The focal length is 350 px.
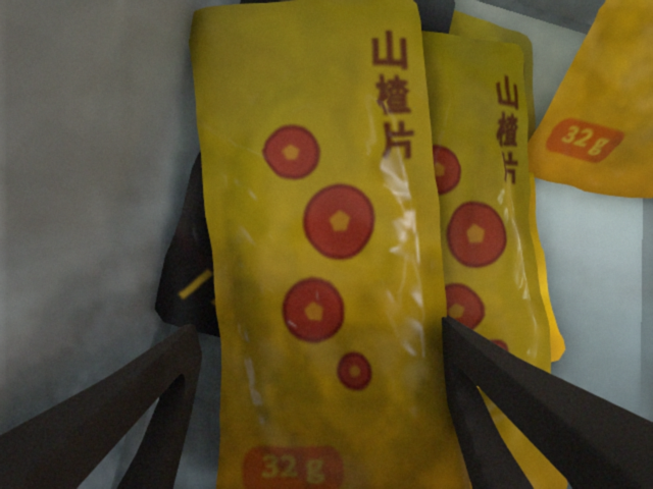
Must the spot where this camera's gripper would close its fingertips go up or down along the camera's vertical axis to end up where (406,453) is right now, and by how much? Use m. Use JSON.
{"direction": "down", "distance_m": 0.034}

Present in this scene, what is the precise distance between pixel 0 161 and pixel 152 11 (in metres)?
0.059

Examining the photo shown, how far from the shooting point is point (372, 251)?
11.0 centimetres

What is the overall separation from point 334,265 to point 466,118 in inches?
2.90

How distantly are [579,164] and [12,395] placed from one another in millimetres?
209

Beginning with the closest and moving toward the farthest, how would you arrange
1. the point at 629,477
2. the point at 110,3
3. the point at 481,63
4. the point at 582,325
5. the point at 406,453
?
the point at 629,477, the point at 110,3, the point at 406,453, the point at 481,63, the point at 582,325

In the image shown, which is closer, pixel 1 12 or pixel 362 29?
pixel 1 12

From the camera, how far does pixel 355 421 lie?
0.106 m

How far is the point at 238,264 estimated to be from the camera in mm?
113

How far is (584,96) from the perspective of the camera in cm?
14.3

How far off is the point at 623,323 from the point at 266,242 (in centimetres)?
16.0

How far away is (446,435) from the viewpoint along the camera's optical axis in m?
0.105

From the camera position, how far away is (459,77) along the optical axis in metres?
0.128

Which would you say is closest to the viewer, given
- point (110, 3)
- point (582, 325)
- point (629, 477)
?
point (629, 477)

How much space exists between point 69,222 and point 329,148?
0.071 meters

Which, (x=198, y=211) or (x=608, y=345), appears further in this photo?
(x=608, y=345)

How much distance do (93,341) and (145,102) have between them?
0.068 metres

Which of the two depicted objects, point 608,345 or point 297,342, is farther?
point 608,345

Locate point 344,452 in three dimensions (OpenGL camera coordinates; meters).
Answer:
(0.005, -0.063, -0.106)

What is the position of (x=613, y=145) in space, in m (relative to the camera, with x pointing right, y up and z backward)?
(0.123, 0.043, -0.152)

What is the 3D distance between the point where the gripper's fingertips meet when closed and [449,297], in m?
0.047

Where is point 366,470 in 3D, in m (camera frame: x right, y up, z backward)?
(0.012, -0.067, -0.105)

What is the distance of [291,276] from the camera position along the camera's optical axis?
0.109m

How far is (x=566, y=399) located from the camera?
0.063 m

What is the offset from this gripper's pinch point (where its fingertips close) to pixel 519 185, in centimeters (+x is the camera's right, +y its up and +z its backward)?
(7.9, 5.2, -2.5)

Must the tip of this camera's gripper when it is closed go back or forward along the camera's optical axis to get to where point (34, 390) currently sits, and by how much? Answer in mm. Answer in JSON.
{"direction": "back", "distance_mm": 35}

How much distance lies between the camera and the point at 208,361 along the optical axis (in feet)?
0.422
